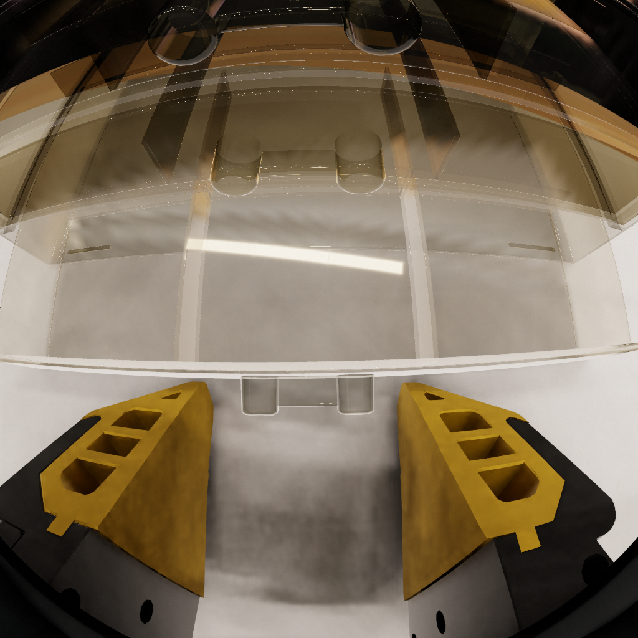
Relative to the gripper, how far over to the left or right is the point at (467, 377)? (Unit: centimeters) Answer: 5.5 centimeters right
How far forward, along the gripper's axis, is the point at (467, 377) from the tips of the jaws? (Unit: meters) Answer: roughly 0.006 meters
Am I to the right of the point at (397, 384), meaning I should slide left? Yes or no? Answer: no
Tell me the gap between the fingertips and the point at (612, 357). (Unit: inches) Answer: roughly 5.2 inches
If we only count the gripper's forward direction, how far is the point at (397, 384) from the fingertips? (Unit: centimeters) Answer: roughly 0.5 centimeters
